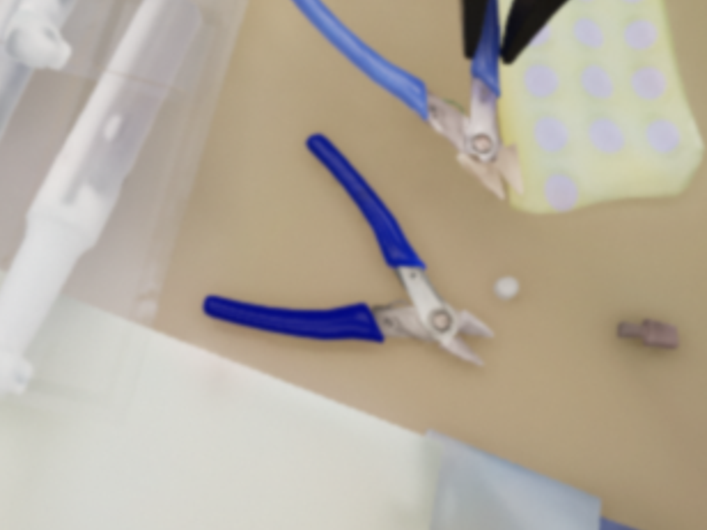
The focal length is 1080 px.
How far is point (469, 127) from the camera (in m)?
0.488
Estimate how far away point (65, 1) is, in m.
0.474
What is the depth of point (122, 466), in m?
0.459
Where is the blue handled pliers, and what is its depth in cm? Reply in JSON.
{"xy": [483, 157], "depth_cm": 48.5}
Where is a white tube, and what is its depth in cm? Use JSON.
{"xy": [44, 246], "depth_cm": 45.8}
